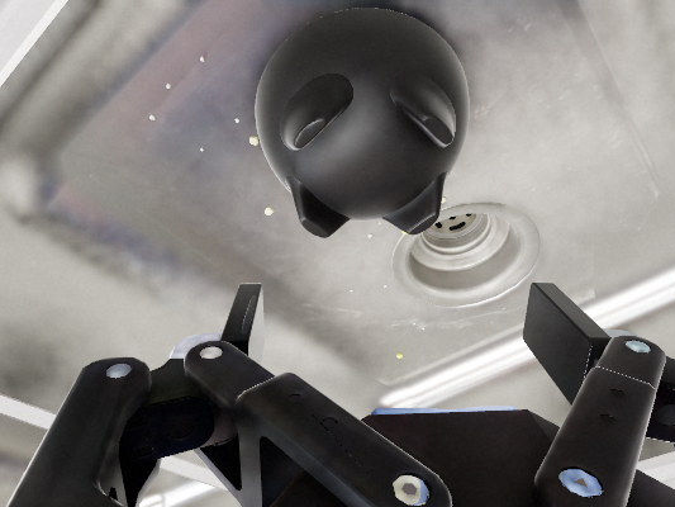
Measured from the camera, the black bowl at pixel x=404, y=90 is 23 cm away.
Measured from the camera, the spot at x=507, y=276 is 41 cm away.
Measured from the camera, the spot at x=522, y=302 is 42 cm away.
Measured from the camera, the spot at x=474, y=326 is 44 cm away.
Measured from the camera, the spot at x=101, y=127 is 29 cm away.
Measured from the camera, the spot at x=147, y=399 is 11 cm away.
